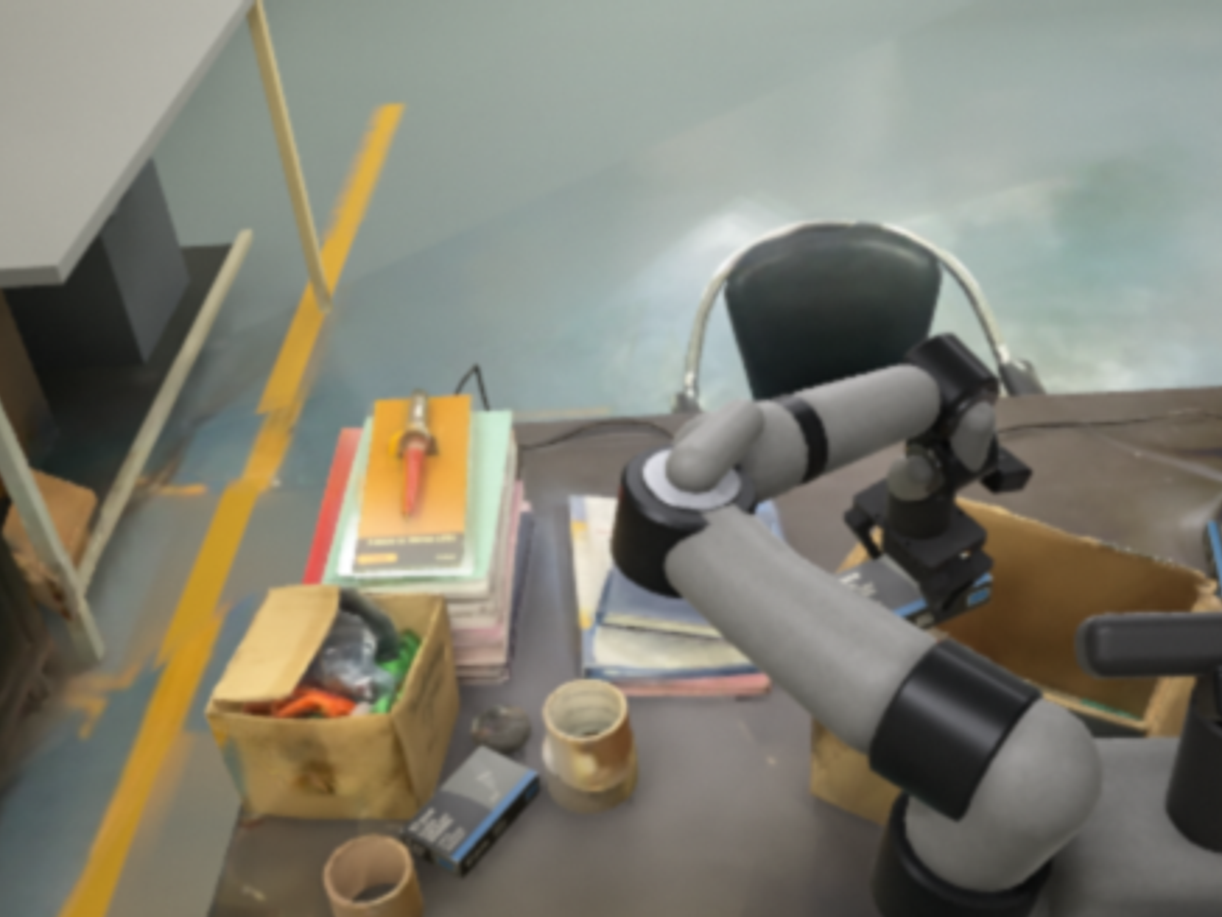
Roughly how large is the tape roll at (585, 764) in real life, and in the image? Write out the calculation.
True span ≈ 11.6 cm
Edge pixels: (578, 679), (601, 790)
Apparent span = √((601 - 578)² + (790 - 679)²) = 113 px
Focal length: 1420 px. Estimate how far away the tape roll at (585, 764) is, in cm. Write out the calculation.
Depth = focal length · true span / apparent span = 1420 · 11.6 / 113 = 145.8 cm
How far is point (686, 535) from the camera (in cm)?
86.5
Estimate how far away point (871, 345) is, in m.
2.445
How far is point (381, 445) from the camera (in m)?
1.703
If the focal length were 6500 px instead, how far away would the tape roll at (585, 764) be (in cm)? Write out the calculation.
Depth = focal length · true span / apparent span = 6500 · 11.6 / 113 = 667.3 cm
